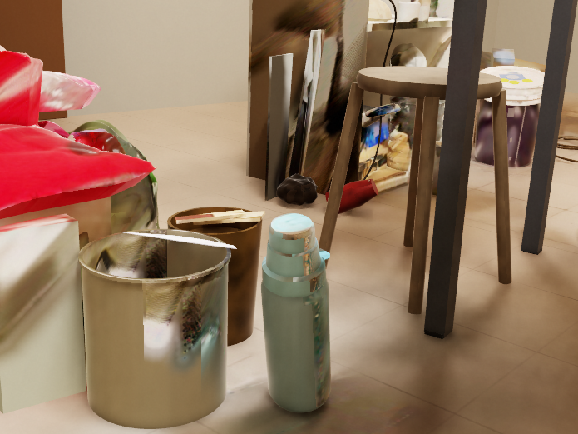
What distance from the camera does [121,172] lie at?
1214 mm

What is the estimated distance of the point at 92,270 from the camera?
44.51 inches

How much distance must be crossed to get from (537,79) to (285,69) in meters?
1.030

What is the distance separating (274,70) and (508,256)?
889 mm

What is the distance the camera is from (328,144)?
2.398 m

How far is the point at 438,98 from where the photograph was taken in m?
1.543

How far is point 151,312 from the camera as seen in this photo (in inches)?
44.16

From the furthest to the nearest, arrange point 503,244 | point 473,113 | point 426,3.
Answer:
point 426,3
point 503,244
point 473,113

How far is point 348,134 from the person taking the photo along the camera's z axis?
1726mm

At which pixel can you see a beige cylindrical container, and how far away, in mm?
[170,283], 1115 mm

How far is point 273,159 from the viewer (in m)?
2.334

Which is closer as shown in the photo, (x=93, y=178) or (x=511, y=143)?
(x=93, y=178)

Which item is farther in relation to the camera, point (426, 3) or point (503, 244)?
point (426, 3)

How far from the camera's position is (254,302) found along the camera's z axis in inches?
57.98

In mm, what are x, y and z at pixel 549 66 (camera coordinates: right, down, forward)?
(614, -355, 1859)

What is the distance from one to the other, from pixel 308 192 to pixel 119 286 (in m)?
1.212

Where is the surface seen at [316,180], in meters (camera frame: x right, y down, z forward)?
(0.085, -0.114, 2.457)

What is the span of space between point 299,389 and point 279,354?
6.6 centimetres

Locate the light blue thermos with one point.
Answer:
(303,293)

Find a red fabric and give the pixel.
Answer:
(23, 162)
